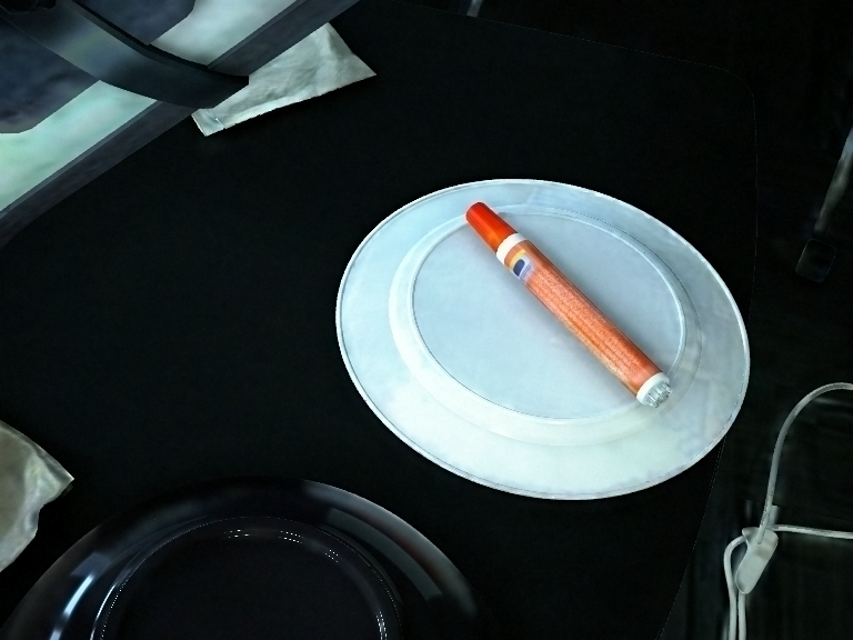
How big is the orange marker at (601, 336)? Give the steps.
Physical size ≈ 10.5 cm
Opposite edges: (504, 240), (665, 400)
Size in pixels = √((665 - 504)² + (400 - 240)²) = 227 px
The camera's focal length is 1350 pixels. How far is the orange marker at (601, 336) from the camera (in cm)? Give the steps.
Depth = focal length · physical size / size in pixels = 1350 · 10.5 / 227 = 62.4 cm
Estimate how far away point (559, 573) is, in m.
0.54
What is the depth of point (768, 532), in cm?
139.8
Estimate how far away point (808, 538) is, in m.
1.43
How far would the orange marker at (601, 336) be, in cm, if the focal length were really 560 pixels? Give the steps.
Depth = focal length · physical size / size in pixels = 560 · 10.5 / 227 = 25.9 cm
